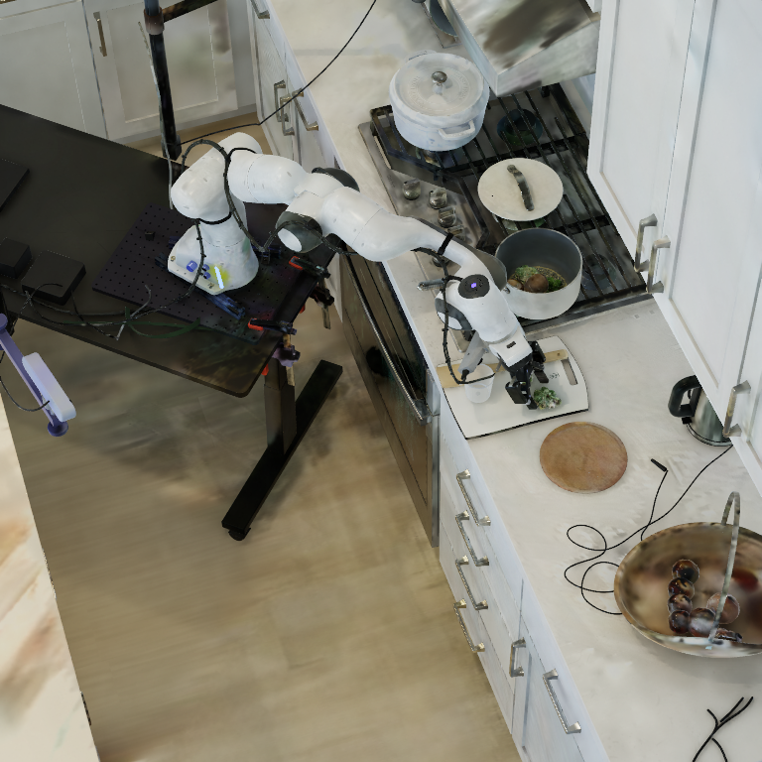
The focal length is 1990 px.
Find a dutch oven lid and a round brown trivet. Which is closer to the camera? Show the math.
Dutch oven lid: at (421, 100), depth: about 478.0 cm
Round brown trivet: at (558, 463), depth: about 432.6 cm
Comparison: 432.6 < 478.0
Closer to the camera: round brown trivet
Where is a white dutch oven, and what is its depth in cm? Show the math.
Pixel: (462, 132)
Edge pixels: (396, 128), (479, 128)
Apparent size = 479 - 396 = 83 px
Real size: about 20.2 cm
Depth = focal length * real size / apparent size = 1990 * 20.2 / 83 = 484.3 cm
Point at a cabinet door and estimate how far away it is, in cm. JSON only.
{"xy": [631, 110], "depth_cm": 378.2}
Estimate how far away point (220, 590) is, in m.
5.25
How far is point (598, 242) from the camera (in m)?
4.73
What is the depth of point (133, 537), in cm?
535.4
